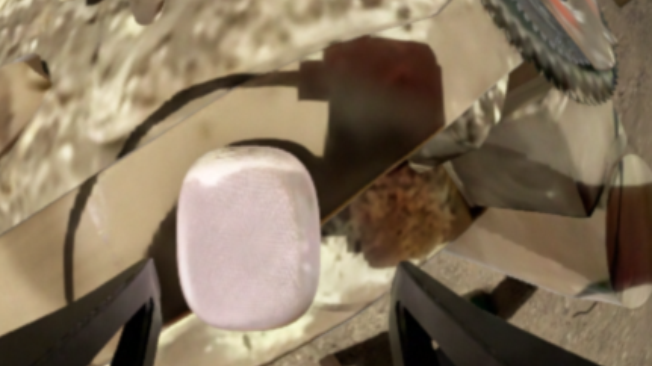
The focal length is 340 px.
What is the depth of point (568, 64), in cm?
16.8
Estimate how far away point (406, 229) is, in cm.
28.9
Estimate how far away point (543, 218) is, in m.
0.221
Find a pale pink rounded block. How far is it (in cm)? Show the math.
Pixel: (259, 200)
Edges: (248, 146), (248, 330)
Span in the image = 330 - 146 = 184 px
Actual span: about 6.1 cm
Depth = focal length * actual span / span in the image = 340 * 6.1 / 184 = 11.3 cm
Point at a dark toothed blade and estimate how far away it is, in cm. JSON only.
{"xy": [512, 18], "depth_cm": 16.9}
